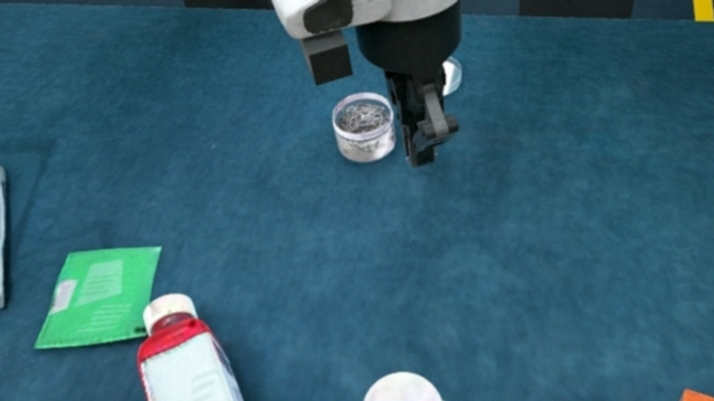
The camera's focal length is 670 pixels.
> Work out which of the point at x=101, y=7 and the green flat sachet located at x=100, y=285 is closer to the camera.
green flat sachet located at x=100, y=285
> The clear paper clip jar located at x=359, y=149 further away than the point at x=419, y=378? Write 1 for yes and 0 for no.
1
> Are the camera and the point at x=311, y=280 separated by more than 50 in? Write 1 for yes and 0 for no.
0
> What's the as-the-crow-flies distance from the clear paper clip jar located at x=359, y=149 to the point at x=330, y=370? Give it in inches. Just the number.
8.5
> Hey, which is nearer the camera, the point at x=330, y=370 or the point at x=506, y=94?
point at x=330, y=370
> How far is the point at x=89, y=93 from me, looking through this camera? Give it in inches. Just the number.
30.8
